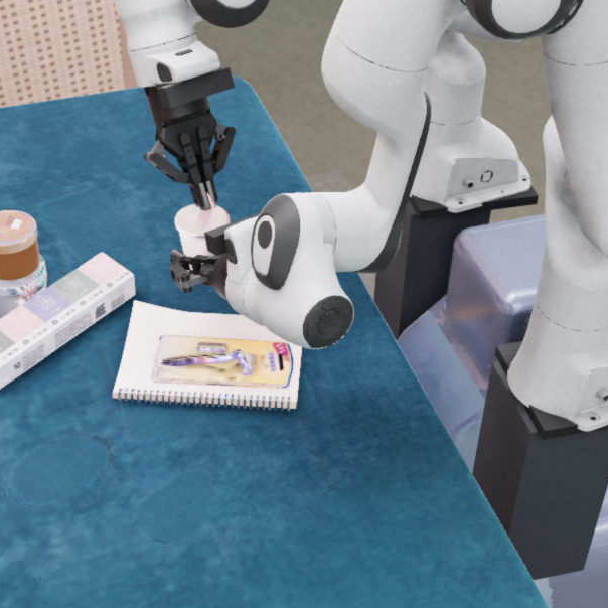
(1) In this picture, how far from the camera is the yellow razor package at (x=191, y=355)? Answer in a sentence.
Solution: From where the picture was taken, the yellow razor package at (x=191, y=355) is about 1.63 meters away.
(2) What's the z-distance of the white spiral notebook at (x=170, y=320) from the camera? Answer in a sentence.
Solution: From the lens, the white spiral notebook at (x=170, y=320) is about 1.71 meters away.
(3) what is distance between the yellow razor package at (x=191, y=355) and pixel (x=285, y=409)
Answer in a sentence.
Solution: Pixel (x=285, y=409) lies at a distance from the yellow razor package at (x=191, y=355) of about 0.15 meters.
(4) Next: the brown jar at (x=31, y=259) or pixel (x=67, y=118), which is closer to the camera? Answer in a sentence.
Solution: Comparing the brown jar at (x=31, y=259) with pixel (x=67, y=118), the nearer to the camera is the brown jar at (x=31, y=259).
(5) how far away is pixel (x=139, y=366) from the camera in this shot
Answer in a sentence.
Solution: The estimated depth of pixel (x=139, y=366) from the camera is 1.64 meters.
